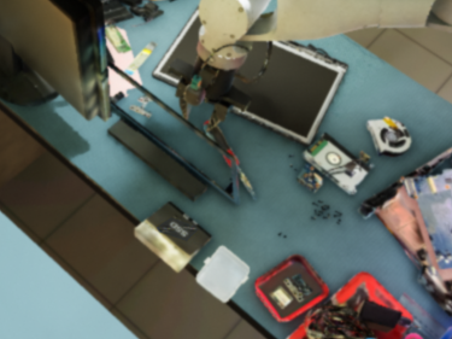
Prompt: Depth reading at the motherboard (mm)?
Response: approximately 1065 mm

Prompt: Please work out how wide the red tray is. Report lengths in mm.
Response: approximately 100 mm

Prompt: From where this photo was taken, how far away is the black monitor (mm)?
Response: approximately 1019 mm

